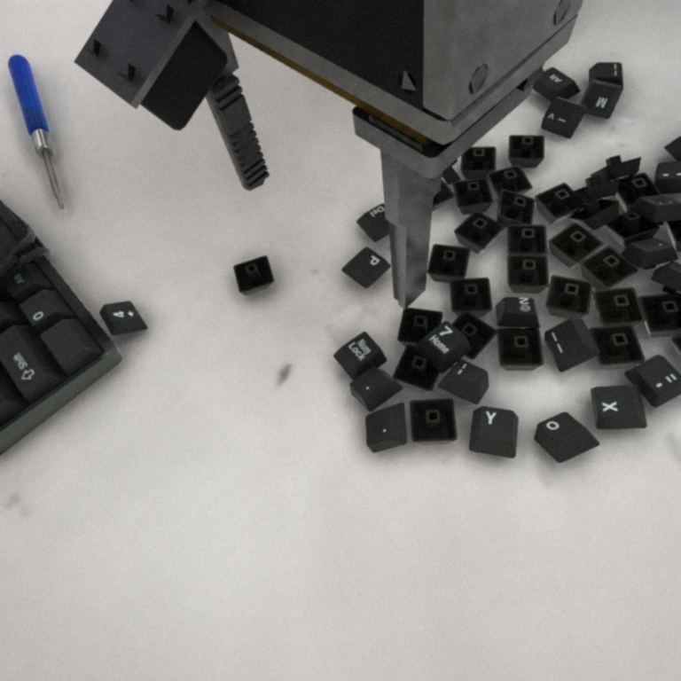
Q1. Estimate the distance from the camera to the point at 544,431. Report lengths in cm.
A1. 21.5

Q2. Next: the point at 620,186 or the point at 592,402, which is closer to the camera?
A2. point at 592,402

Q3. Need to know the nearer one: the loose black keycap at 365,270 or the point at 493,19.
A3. point at 493,19

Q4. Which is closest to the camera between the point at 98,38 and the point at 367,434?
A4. point at 98,38

